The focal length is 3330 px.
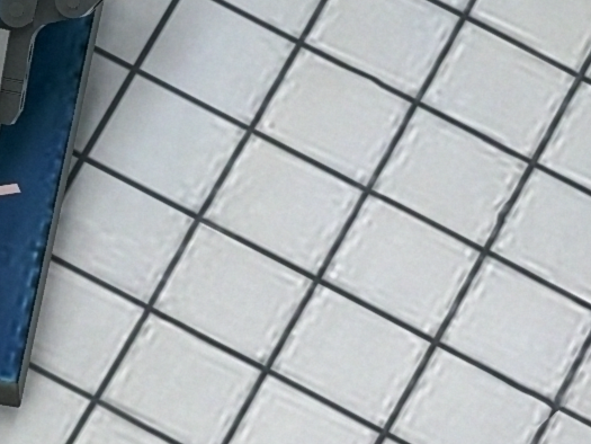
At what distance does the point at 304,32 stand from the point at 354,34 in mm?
18

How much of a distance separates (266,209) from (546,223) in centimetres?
10.0

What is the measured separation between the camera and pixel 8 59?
1.102 m

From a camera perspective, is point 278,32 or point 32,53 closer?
point 32,53

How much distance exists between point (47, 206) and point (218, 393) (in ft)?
0.290

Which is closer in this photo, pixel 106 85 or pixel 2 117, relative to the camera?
pixel 2 117

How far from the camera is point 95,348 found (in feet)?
3.792

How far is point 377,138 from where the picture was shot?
1.187 meters

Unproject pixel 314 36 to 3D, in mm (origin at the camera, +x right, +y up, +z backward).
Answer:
(7, 67, -1199)

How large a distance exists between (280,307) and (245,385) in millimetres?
31

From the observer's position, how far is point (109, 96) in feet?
3.894

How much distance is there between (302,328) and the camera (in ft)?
3.813

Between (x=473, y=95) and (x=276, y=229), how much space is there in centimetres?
8.8

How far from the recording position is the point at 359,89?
119.3cm

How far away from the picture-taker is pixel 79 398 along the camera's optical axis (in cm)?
115.0

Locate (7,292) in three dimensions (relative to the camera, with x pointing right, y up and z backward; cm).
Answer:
(-9.7, -2.4, -112.7)

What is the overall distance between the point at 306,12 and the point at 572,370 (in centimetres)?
16.2

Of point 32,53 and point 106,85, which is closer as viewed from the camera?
point 32,53

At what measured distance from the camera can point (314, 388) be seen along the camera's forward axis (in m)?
1.155

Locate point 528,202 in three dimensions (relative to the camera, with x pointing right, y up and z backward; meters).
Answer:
(0.083, 0.007, -1.183)

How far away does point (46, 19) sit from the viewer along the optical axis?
1.100 m
